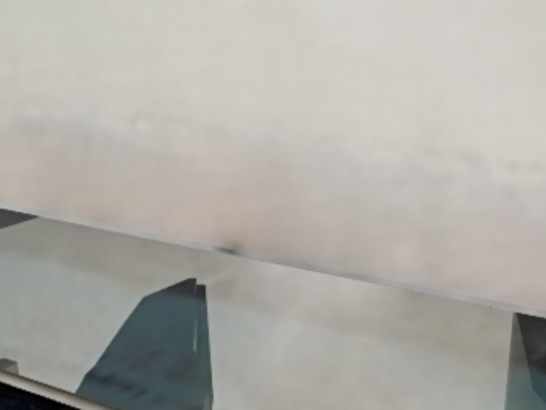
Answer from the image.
depth at point (520,225) = 13.3cm.
depth at point (296,82) = 14.8cm.
depth at point (487,234) = 13.6cm.
depth at point (535,126) = 12.8cm.
depth at point (475,242) = 13.7cm.
depth at point (467,31) = 13.1cm.
camera range to point (277,27) = 14.7cm.
point (277,27) → point (467,31) length = 2.8cm.
